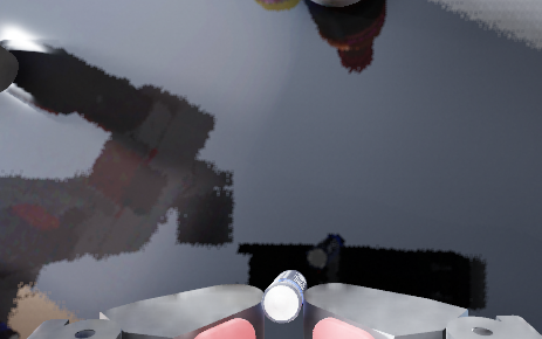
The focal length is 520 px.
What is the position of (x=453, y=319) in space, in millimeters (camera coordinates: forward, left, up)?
(164, -59, -48)

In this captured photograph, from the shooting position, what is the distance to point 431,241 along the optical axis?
0.25 metres

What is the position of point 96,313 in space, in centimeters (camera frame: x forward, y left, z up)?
(29.1, 9.7, -8.1)

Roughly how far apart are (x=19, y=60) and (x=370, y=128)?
20.5 centimetres

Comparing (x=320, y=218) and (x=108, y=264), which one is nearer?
(x=320, y=218)

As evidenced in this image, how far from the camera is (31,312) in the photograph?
0.30 m

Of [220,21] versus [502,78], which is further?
[220,21]

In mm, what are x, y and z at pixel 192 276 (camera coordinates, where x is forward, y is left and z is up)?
(279, 42, -58)

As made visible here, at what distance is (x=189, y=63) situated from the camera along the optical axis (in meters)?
0.28

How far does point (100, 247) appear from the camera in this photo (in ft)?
0.96

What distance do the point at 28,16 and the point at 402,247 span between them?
9.66 inches

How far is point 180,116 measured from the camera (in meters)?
0.28

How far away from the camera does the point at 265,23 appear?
274mm

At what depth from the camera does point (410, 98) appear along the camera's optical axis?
257mm

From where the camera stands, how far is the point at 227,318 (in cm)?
17.3

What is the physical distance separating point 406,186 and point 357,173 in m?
0.03

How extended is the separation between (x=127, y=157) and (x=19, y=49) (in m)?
0.09

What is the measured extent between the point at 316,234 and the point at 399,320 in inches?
3.96

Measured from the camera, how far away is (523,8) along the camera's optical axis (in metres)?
0.25

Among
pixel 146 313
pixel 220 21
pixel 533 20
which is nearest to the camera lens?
pixel 146 313

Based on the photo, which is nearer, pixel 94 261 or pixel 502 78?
pixel 502 78

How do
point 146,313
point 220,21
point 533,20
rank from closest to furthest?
point 146,313 → point 533,20 → point 220,21

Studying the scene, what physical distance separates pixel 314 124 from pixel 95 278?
0.15 m
